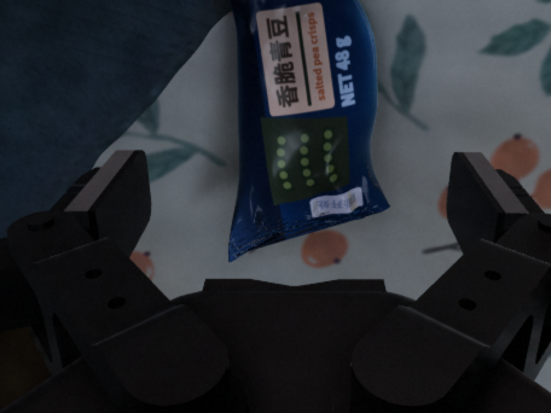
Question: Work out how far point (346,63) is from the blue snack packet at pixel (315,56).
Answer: 0.012 m

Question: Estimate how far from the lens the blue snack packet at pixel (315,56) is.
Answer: 0.195 m

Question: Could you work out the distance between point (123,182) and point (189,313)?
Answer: 0.068 m

